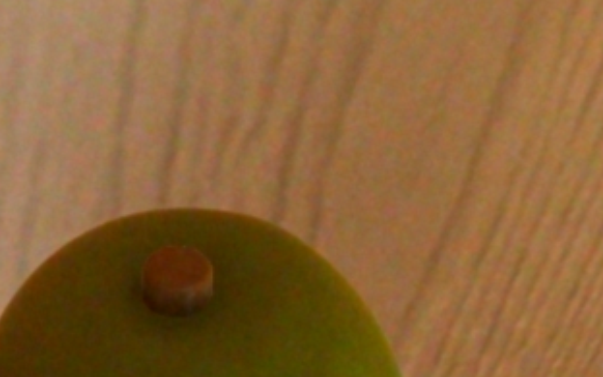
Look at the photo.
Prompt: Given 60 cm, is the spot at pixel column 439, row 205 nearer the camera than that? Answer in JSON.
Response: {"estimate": true}

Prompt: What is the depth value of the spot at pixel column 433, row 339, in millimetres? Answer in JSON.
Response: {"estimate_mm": 272}

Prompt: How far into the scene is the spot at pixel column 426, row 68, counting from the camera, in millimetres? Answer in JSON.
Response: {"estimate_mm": 216}

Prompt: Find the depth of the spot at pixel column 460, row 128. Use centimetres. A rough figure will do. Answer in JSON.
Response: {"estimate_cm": 23}

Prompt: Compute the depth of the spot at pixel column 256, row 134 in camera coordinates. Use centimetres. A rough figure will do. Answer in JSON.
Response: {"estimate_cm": 21}

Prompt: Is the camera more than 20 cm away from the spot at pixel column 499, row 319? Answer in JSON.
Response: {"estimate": true}

